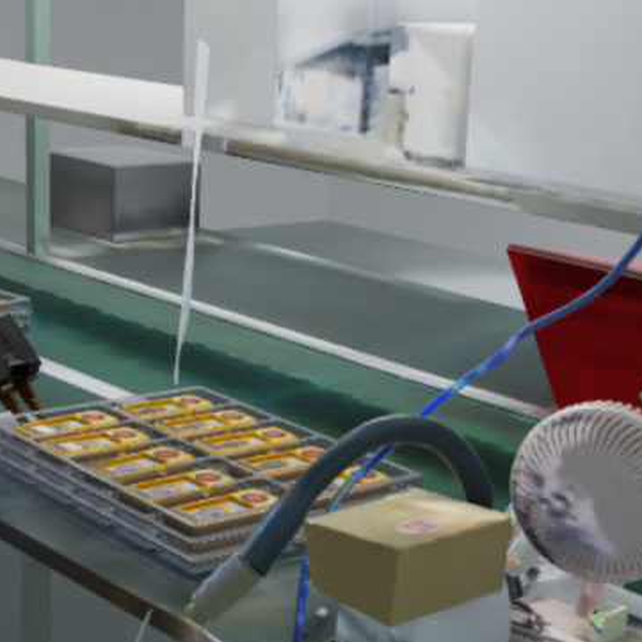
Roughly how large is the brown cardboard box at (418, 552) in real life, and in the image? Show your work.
Real size ≈ 20.9 cm
Endpoints: (306, 585), (512, 526)
Apparent size = sqrt((512 - 306)^2 + (585 - 526)^2) = 214 px
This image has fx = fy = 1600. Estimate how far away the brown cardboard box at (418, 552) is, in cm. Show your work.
Distance = focal length * real size / apparent size = 1600 * 20.9 / 214 = 156.3 cm
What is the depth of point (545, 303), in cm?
253.2
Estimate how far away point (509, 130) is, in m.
1.90
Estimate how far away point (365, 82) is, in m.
2.08
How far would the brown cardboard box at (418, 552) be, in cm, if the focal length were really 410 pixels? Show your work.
Distance = focal length * real size / apparent size = 410 * 20.9 / 214 = 40.0 cm
